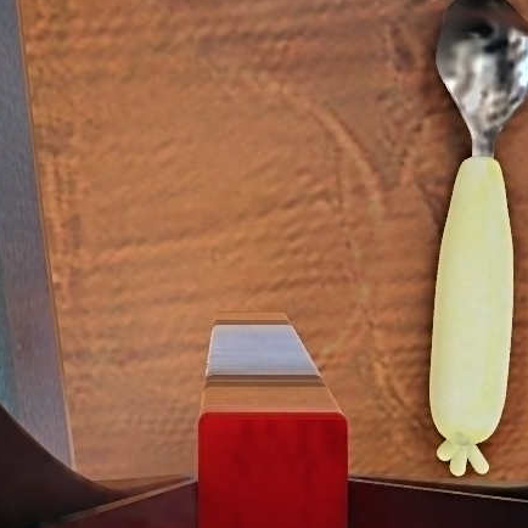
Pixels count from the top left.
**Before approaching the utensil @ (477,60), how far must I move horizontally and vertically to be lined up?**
Approximately 7 cm right and 5 cm up.

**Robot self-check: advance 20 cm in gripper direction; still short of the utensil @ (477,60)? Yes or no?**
no

